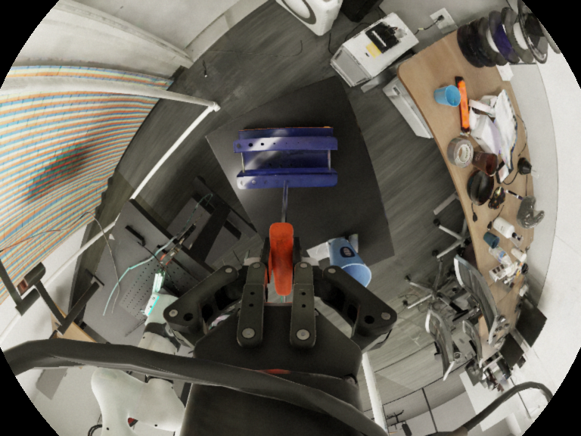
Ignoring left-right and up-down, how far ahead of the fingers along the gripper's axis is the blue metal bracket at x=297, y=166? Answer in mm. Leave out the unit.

314

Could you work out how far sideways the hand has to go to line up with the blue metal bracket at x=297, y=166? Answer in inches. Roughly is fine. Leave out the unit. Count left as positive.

-1

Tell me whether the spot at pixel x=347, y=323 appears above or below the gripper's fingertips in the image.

below

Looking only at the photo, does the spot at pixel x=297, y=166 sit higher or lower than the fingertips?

higher

